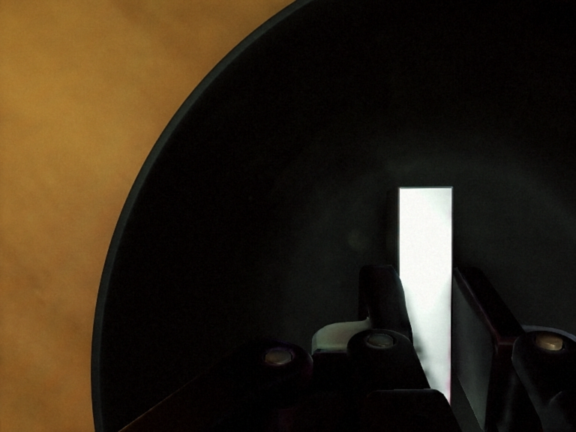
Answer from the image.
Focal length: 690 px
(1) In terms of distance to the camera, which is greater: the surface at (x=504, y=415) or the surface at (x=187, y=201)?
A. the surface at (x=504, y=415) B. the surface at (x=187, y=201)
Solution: B. the surface at (x=187, y=201)
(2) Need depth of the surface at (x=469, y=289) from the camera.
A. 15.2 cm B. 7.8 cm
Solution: A. 15.2 cm
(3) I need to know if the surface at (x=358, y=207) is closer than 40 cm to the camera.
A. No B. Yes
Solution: B. Yes
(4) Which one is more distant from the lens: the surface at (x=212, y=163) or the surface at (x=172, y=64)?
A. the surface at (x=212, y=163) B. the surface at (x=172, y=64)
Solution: B. the surface at (x=172, y=64)
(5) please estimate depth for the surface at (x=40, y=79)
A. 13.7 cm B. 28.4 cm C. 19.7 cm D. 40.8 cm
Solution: C. 19.7 cm
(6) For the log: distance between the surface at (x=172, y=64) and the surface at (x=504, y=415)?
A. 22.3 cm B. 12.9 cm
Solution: B. 12.9 cm
